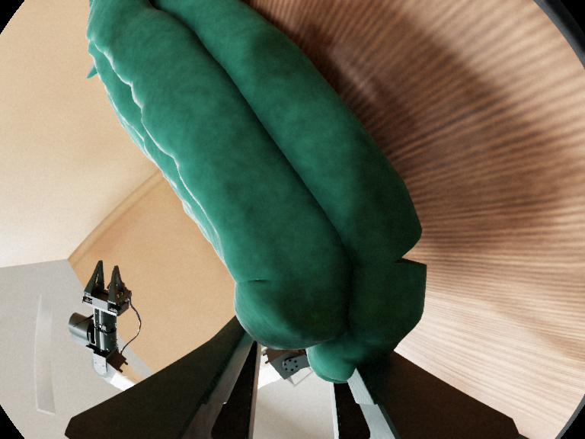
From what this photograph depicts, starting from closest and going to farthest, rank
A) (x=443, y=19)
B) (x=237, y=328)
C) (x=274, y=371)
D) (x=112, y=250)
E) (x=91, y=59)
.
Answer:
(x=443, y=19), (x=237, y=328), (x=91, y=59), (x=274, y=371), (x=112, y=250)

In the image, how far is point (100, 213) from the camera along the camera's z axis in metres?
0.81

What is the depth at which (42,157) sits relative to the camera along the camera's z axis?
0.33 m

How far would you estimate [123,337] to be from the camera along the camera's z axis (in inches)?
32.66

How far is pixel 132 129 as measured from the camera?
0.09m

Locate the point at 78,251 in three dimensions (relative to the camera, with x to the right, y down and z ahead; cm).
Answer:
(-102.1, 15.5, 81.0)

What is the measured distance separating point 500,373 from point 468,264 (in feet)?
0.28

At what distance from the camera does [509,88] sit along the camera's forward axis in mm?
24

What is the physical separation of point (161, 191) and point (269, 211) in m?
1.08

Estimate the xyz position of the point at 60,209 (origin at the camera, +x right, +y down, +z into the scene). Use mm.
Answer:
(-778, -32, 530)

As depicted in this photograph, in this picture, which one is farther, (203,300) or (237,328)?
(203,300)

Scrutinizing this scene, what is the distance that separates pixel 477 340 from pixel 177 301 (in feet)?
3.51

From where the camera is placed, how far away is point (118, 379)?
0.36m

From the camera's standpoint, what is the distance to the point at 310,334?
0.04m

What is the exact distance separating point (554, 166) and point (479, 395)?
19.4cm

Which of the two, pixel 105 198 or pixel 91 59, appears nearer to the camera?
pixel 91 59

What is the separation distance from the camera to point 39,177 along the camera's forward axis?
1.172 feet
